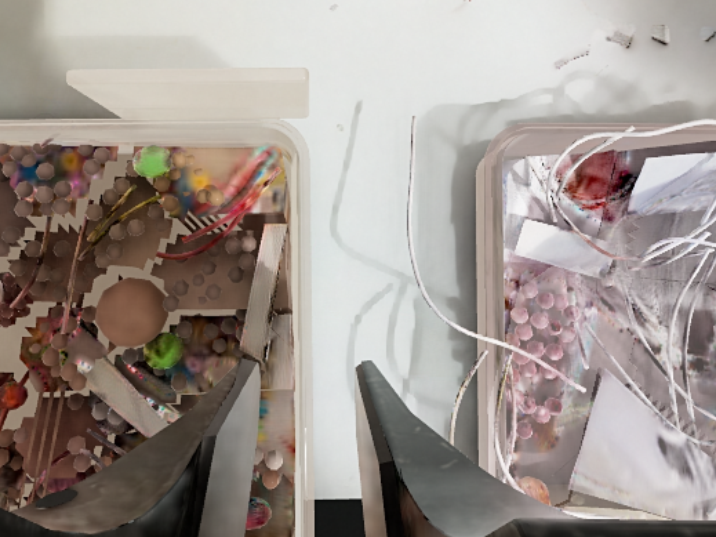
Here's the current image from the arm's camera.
Is the point at <55, 153> leftward or rightward of the gripper? Tell me briefly.
Answer:
Pretty sure it's left.
In this picture, the point at <15, 303> is left of the gripper or right? Tell me briefly.
Answer:
Left, judging by the image.
How far across, left or right, is the point at <286, 392> from the jaws? Tell me briefly.
Answer:
Roughly 0.7cm to the left.
Tell me the along-axis distance from the gripper's tips to the point at <15, 303>. Tell me briefly.
Answer:
Roughly 3.0cm.
What's the remaining forward stroke to the point at <55, 153>? Tell me briefly.
Answer:
7.2cm or so.
From the fingertips, how far forward (along the gripper axis) is the point at <286, 392>? Tell me briefly.
Answer:
I'd say 2.1cm.
